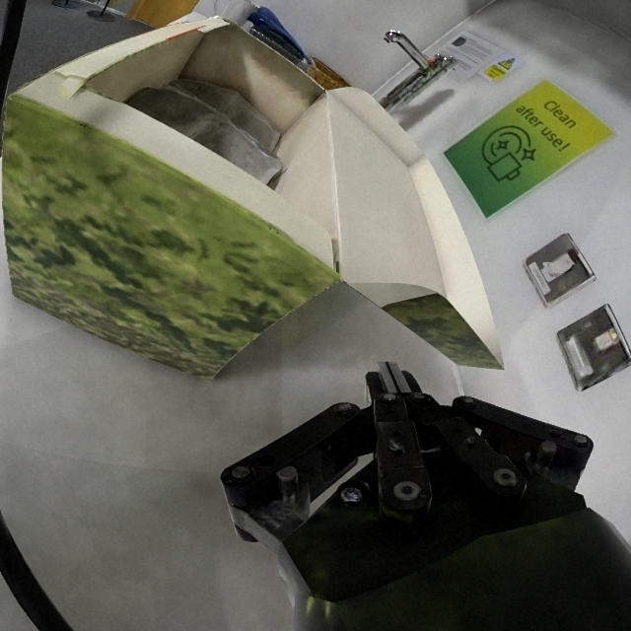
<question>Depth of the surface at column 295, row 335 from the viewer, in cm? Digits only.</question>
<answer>25.9</answer>
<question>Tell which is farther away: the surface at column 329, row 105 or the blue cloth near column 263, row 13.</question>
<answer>blue cloth near column 263, row 13</answer>
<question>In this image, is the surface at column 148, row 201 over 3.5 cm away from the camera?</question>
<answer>yes</answer>
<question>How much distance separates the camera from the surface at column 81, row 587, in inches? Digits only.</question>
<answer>3.2</answer>
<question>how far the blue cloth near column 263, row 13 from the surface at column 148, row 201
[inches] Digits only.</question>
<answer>31.0</answer>
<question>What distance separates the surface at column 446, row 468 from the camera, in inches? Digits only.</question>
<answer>3.2</answer>
